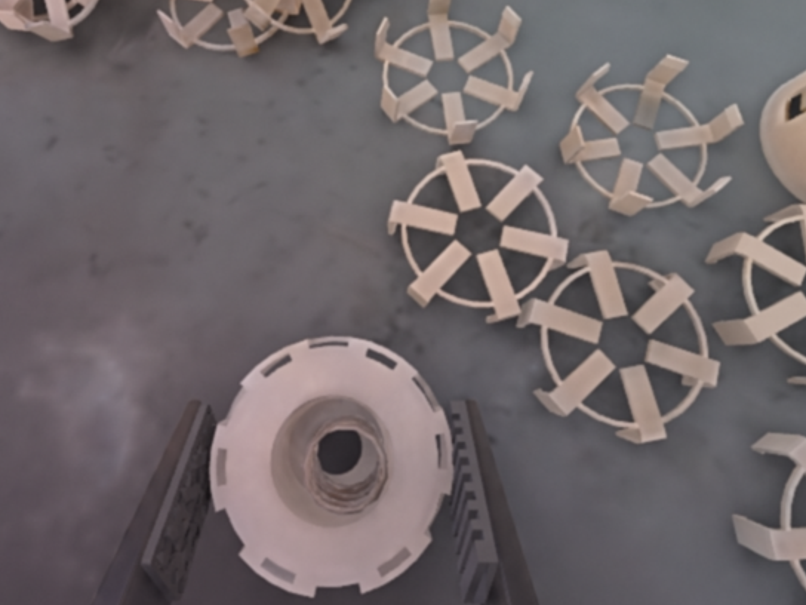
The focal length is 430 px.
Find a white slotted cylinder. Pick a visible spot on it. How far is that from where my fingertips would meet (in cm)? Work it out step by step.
Where the fingertips would meet: at (334, 427), depth ≈ 12.2 cm
White slotted cylinder: at (380, 544), depth ≈ 10.7 cm
Forward = object depth - fingertip depth = 10.7 - 12.2 = -1.5 cm
Right of the fingertips ≈ 1.3 cm
Down from the fingertips ≈ 2.4 cm
Distance = sqrt(forward^2 + right^2 + down^2) = sqrt((-1.5)^2 + 1.3^2 + 2.4^2) = 3.1 cm
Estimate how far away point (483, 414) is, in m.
0.150
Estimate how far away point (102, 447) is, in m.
0.147
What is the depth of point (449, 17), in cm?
18.7
